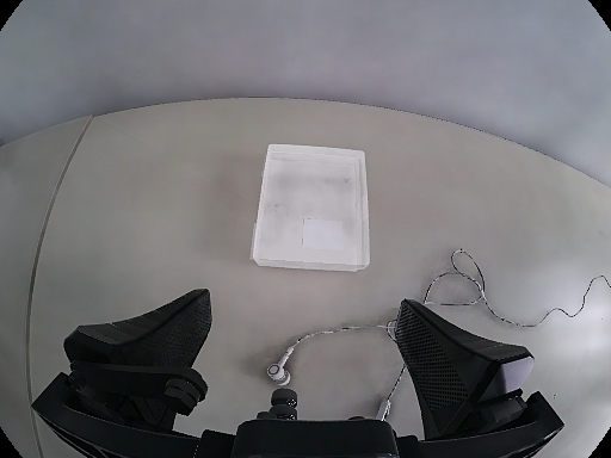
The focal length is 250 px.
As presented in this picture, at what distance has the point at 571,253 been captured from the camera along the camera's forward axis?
22.5 cm

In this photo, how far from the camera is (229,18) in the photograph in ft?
0.569

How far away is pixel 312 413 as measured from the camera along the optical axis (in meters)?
0.168

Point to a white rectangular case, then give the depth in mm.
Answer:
[306,196], 202 mm

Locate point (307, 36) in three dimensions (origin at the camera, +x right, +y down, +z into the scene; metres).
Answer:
(0.002, -0.190, 0.197)

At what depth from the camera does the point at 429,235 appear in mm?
224

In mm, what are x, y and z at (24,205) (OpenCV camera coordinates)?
(-438, -36, 211)

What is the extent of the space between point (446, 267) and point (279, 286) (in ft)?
0.520

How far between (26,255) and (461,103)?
0.614m

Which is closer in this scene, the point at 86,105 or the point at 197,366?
the point at 197,366

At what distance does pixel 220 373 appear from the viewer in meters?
0.176

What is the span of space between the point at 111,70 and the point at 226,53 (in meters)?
0.162

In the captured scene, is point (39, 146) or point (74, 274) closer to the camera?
point (74, 274)

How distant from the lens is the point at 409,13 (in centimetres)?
15.7

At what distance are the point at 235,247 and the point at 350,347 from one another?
13.0 cm

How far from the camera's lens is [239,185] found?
234mm

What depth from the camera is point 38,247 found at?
19.6 cm
